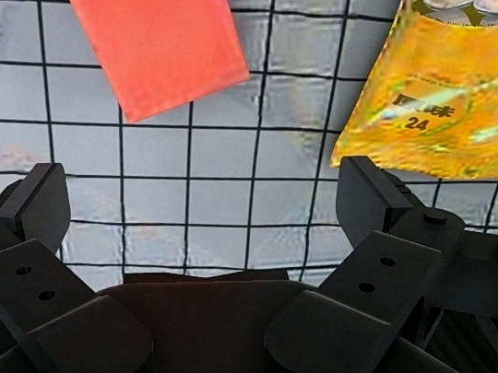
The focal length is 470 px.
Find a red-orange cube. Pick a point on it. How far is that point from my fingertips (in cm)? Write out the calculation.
Where the fingertips would meet: at (202, 179), depth ≈ 15.3 cm
Red-orange cube: at (148, 41), depth ≈ 22.9 cm
Ahead = object depth - fingertip depth = 22.9 - 15.3 = 7.6 cm
Right of the fingertips ≈ -2.6 cm
Down from the fingertips ≈ -6.9 cm
Straight-line distance = √(ahead² + right² + down²) = √(7.6² + (-2.6)² + (-6.9)²) = 10.6 cm
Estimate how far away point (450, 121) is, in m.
0.293
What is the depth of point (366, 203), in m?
0.123
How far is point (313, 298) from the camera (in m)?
0.067
